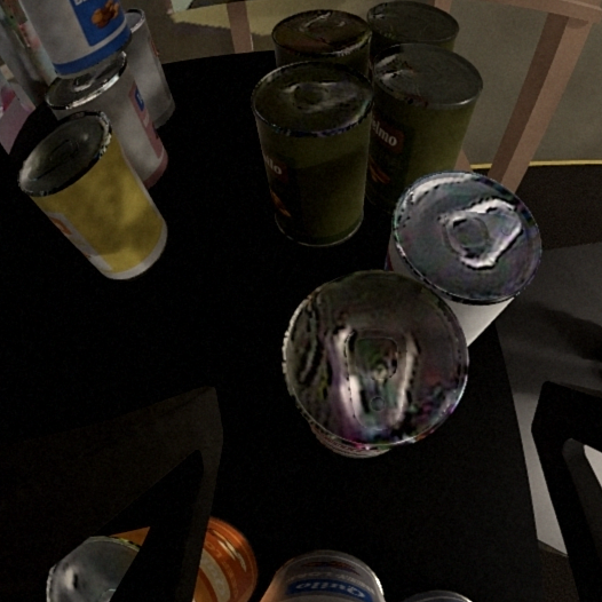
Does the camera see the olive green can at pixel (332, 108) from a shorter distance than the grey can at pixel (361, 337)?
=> No
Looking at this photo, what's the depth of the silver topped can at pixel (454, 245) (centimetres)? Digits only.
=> 12.4
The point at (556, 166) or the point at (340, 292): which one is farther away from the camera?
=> point at (556, 166)
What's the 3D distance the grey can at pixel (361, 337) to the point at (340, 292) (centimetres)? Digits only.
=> 1.6
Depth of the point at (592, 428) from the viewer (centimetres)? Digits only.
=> 5.7
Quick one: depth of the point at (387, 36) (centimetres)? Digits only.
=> 17.8
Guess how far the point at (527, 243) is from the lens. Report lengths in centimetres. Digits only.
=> 12.4
